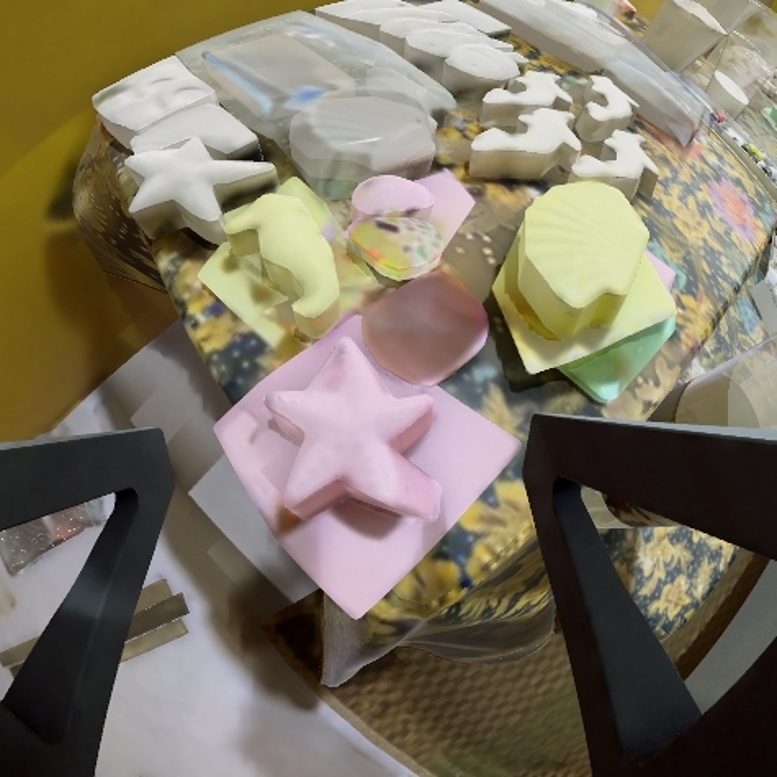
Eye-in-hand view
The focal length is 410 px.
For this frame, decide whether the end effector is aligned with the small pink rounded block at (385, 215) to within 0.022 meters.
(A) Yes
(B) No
(B) No
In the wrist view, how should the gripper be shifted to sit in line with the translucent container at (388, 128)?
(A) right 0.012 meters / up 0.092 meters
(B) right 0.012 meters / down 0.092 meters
(A) right 0.012 meters / up 0.092 meters
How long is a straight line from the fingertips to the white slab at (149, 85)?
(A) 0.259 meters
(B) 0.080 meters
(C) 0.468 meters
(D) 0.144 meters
(A) 0.259 meters
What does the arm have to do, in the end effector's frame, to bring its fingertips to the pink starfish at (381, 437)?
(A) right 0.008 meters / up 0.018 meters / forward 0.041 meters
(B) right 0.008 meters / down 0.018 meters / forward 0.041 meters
(B) right 0.008 meters / down 0.018 meters / forward 0.041 meters
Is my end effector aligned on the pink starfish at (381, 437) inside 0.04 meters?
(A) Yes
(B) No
(A) Yes
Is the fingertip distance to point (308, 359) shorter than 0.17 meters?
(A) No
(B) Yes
(B) Yes
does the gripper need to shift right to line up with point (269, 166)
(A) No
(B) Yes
(A) No
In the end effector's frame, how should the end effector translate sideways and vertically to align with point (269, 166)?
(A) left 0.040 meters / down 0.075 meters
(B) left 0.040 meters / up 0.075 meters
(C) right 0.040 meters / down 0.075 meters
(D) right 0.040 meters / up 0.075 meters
(B) left 0.040 meters / up 0.075 meters
